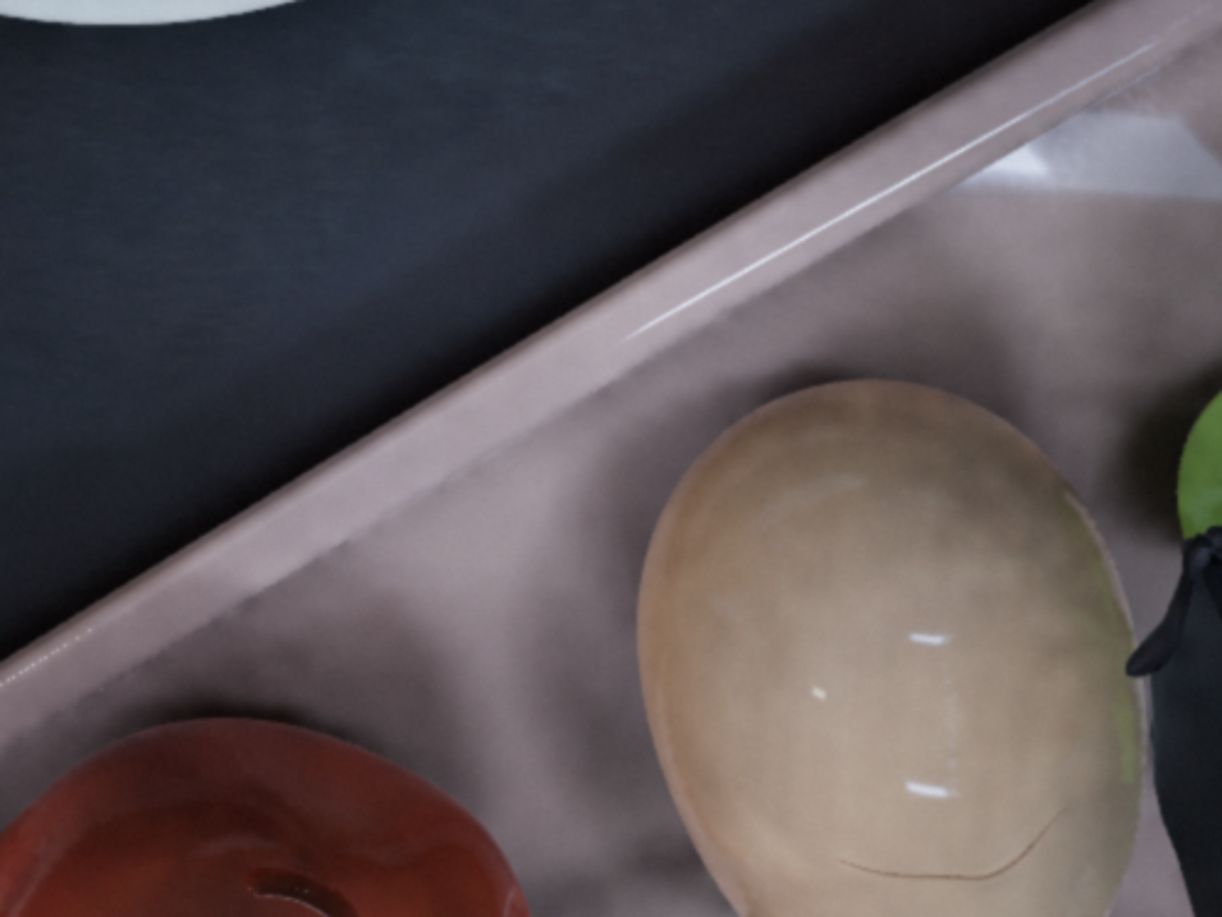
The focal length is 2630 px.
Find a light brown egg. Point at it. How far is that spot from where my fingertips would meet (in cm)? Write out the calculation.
Where the fingertips would meet: pixel (398, 560), depth ≈ 11.2 cm
Light brown egg: pixel (837, 783), depth ≈ 21.0 cm
Forward = object depth - fingertip depth = 21.0 - 11.2 = 9.8 cm
Right of the fingertips ≈ 3.1 cm
Down from the fingertips ≈ 3.1 cm
Straight-line distance = sqrt(forward^2 + right^2 + down^2) = sqrt(9.8^2 + 3.1^2 + 3.1^2) = 10.7 cm
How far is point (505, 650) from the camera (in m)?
0.25
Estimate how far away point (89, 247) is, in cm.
23.5
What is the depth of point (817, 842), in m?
0.21
